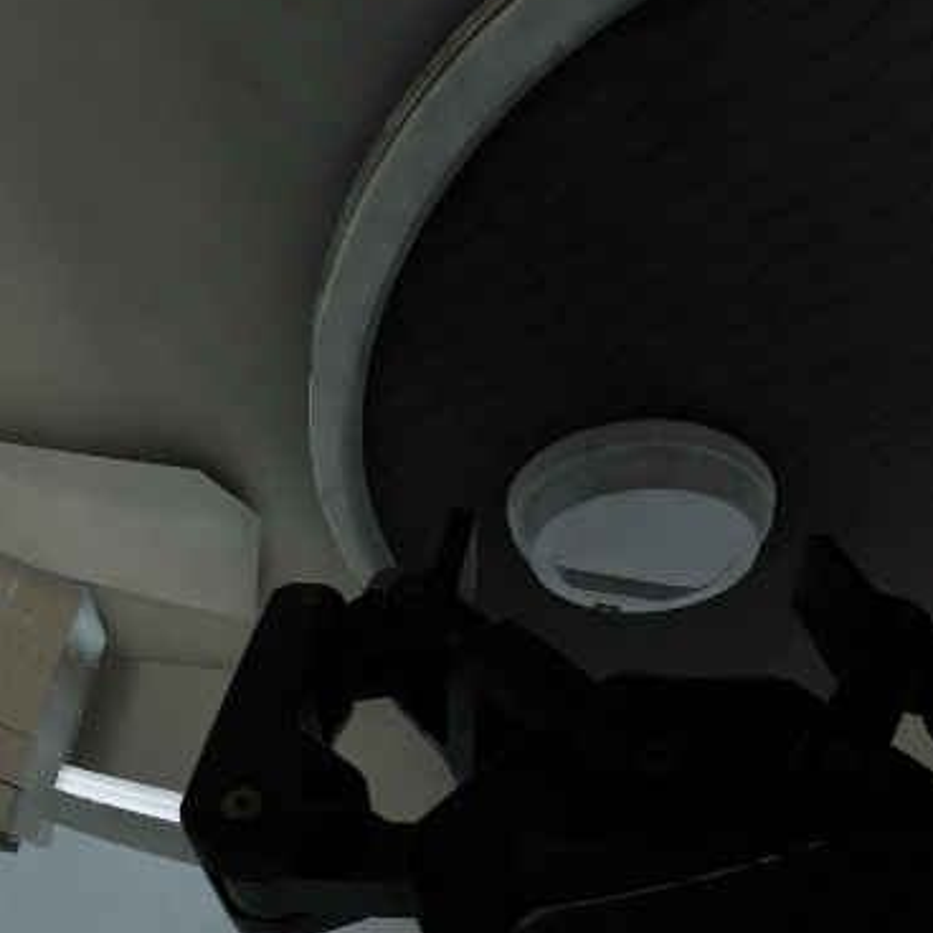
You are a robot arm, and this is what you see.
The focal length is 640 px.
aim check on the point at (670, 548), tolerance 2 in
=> Yes.
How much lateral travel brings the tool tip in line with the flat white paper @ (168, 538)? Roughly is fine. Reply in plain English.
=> Seen from the wrist camera, the flat white paper @ (168, 538) is offset from the fingertips by 0.22 m left.
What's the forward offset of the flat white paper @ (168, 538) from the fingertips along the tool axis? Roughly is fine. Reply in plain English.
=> Along the gripper's pointing direction, the flat white paper @ (168, 538) lies ahead of the fingertips by 0.10 m.
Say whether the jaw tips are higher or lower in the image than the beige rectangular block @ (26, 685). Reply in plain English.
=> The jaw tips are higher in the image.
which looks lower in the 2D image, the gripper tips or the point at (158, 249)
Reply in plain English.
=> The gripper tips are lower in the 2D image.
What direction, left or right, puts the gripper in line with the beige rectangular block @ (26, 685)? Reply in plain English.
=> Horizontally, the beige rectangular block @ (26, 685) is offset from the gripper to the left.
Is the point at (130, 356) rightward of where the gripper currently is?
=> No.
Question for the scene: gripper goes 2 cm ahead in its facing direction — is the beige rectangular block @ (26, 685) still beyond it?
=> Yes.
